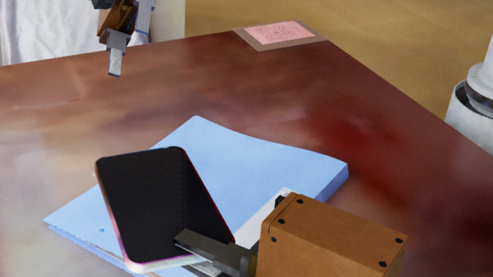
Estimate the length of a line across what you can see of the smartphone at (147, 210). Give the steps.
Real size ≈ 9.3 cm
Opposite edges: (111, 223), (208, 190)
Apparent size = sqrt((208 - 111)^2 + (223 - 190)^2) = 102 px
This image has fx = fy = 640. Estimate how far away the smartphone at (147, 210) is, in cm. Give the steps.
Distance from the camera = focal length * real size / apparent size = 640 * 9.3 / 102 = 58.4 cm
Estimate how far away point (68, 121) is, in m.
0.96
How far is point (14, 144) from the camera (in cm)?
90.7
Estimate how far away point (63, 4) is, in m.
1.69
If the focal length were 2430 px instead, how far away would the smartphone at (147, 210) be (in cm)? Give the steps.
Distance from the camera = focal length * real size / apparent size = 2430 * 9.3 / 102 = 221.6 cm
